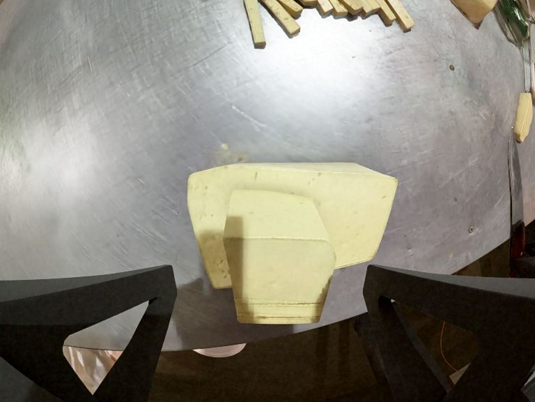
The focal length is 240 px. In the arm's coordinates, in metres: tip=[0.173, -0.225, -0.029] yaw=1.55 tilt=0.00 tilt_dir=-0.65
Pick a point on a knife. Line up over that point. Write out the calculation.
Knife: at (517, 242)
Spot straight below the gripper: (269, 251)
Gap right in the picture ≈ 0.407 m
Gap up in the picture ≈ -0.066 m, after correcting for the viewing angle (in raw pixels, the point is above the landing spot)
Picture right, in the arm's axes = (cos(yaw), sin(yaw)) = (cos(1.55), sin(1.55)) = (0.021, 1.000)
Picture up, in the arm's axes = (-sin(yaw), cos(yaw)) = (-1.000, 0.021)
Move = gap right * picture right + gap up * picture up = 0.407 * (0.021, 1.000) + (-0.066) * (-1.000, 0.021) = (0.075, 0.406) m
Target = tip + move = (0.173, -0.225) + (0.075, 0.406) = (0.248, 0.181) m
Length of the move = sqrt(0.075^2 + 0.406^2) = 0.413 m
Lined up already (within 0.02 m)? 0.413 >= 0.02, so no
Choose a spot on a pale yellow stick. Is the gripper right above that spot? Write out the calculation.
Pale yellow stick: at (256, 22)
Spot straight below the gripper: (269, 251)
Gap right in the picture ≈ -0.013 m
Gap up in the picture ≈ 0.171 m
Picture right, in the arm's axes = (cos(yaw), sin(yaw)) = (cos(1.55), sin(1.55)) = (0.021, 1.000)
Picture up, in the arm's axes = (-sin(yaw), cos(yaw)) = (-1.000, 0.021)
Move = gap right * picture right + gap up * picture up = -0.013 * (0.021, 1.000) + 0.171 * (-1.000, 0.021) = (-0.171, -0.009) m
Target = tip + move = (0.173, -0.225) + (-0.171, -0.009) = (0.002, -0.234) m
Length of the move = sqrt((-0.171)^2 + (-0.009)^2) = 0.171 m
Lined up (within 0.02 m)? 0.171 >= 0.02, so no
